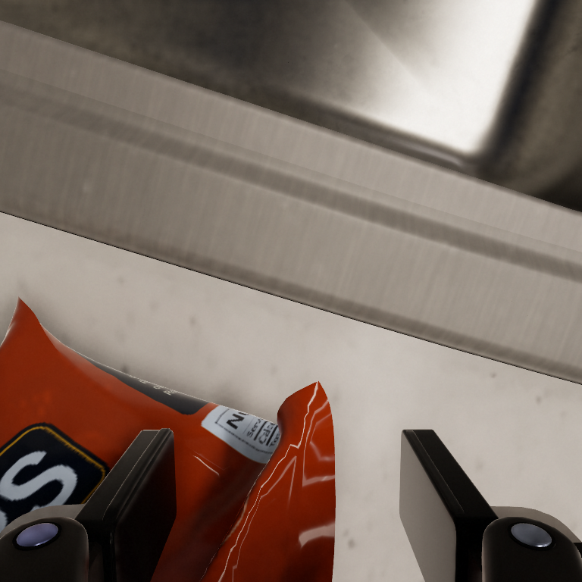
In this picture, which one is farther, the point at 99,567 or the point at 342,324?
the point at 342,324

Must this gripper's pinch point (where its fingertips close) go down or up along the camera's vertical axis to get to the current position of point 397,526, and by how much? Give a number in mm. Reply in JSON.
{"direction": "down", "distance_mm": 39}

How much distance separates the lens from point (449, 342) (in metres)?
0.152

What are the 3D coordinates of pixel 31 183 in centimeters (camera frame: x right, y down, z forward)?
(-7.6, -3.1, 13.9)

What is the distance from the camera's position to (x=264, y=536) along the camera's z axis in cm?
9.5

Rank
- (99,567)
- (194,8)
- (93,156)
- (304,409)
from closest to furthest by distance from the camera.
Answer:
(99,567) → (304,409) → (93,156) → (194,8)

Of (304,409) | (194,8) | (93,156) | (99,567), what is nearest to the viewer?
(99,567)

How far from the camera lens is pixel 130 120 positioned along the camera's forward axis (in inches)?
5.74

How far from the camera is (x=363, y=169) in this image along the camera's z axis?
15.0 centimetres

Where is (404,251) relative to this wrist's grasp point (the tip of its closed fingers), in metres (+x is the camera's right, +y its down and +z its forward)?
(0.035, -0.053, 0.032)

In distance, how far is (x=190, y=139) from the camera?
147 millimetres

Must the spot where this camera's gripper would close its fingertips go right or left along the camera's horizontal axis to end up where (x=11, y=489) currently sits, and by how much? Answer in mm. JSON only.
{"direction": "left", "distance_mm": 66}

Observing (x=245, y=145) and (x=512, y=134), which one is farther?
(x=512, y=134)

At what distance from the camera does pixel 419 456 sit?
0.304 feet

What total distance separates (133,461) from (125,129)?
0.324 ft

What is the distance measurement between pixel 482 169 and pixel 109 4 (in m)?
0.219

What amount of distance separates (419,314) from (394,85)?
0.550 ft

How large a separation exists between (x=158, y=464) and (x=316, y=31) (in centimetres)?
24.4

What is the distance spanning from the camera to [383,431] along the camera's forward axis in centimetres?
15.7

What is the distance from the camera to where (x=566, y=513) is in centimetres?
16.2

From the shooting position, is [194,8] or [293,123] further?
[194,8]

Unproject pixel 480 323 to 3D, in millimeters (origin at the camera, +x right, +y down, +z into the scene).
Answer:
(59, 10, 148)

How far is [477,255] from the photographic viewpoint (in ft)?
0.478

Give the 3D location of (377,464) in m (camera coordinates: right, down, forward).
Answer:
(0.029, 0.058, 0.158)

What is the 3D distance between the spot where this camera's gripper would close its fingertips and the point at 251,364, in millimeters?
46

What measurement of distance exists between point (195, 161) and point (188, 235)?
22 mm

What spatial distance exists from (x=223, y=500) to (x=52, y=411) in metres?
0.050
